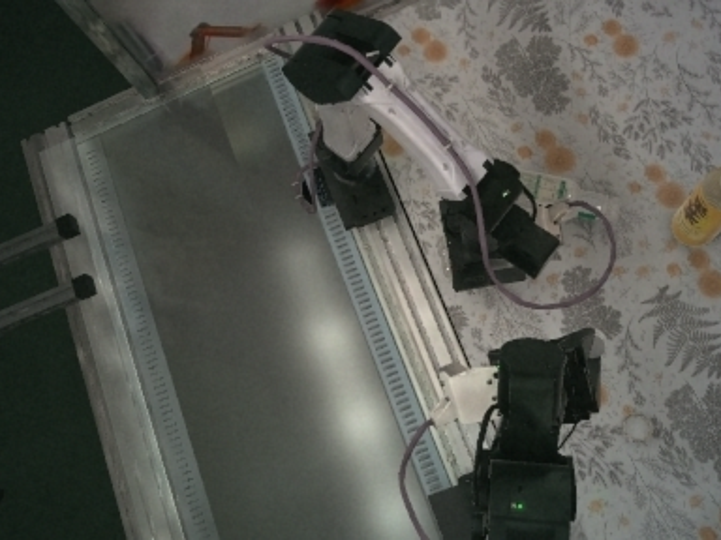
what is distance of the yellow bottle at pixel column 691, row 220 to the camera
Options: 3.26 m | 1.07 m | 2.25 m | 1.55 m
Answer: 1.07 m
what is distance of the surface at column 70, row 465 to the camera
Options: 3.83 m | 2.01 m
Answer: 2.01 m
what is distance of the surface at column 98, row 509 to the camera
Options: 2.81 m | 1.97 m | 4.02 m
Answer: 1.97 m
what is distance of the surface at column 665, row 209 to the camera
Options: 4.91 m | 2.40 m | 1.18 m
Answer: 1.18 m
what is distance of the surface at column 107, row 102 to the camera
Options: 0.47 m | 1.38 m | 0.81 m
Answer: 1.38 m
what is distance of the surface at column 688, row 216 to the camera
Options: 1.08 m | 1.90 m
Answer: 1.08 m
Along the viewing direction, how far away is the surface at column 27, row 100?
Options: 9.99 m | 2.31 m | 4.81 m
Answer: 2.31 m
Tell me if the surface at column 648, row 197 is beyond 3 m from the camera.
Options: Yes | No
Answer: No
